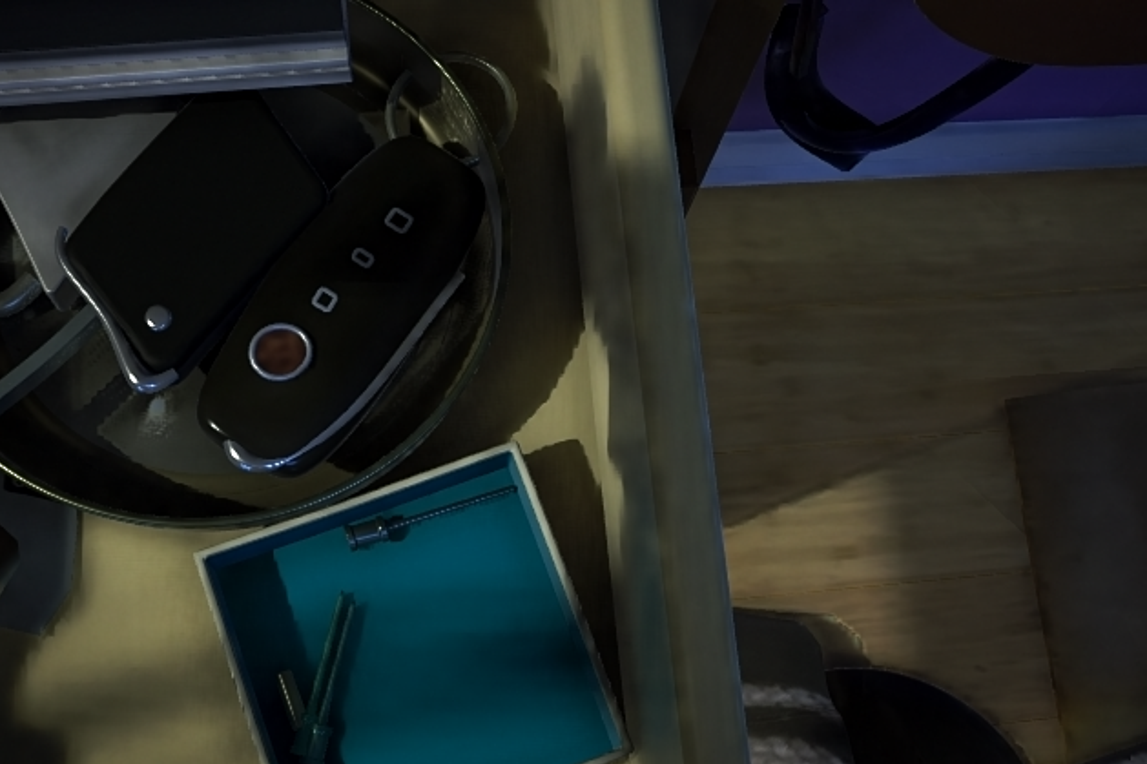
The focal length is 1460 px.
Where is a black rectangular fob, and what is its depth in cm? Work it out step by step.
Location: (139, 270)
Edge pixels: (58, 227), (205, 357)
Span in pixels = sqrt((205 - 58)**2 + (357 - 227)**2) = 196 px
Real span ~ 4.0 cm
Depth = focal length * real span / span in pixels = 1460 * 4.0 / 196 = 29.8 cm
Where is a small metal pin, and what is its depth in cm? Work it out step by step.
Location: (356, 533)
Edge pixels: (346, 539), (514, 490)
Span in pixels = sqrt((514 - 346)**2 + (539 - 490)**2) = 175 px
Real span ~ 3.8 cm
Depth = focal length * real span / span in pixels = 1460 * 3.8 / 175 = 31.7 cm
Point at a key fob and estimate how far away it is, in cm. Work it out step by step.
Location: (340, 367)
Edge pixels: (290, 246), (421, 334)
Span in pixels = sqrt((421 - 290)**2 + (334 - 246)**2) = 158 px
Real span ~ 3.4 cm
Depth = focal length * real span / span in pixels = 1460 * 3.4 / 158 = 31.4 cm
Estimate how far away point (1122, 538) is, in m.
1.395
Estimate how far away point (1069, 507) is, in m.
1.395
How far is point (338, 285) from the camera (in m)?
0.313
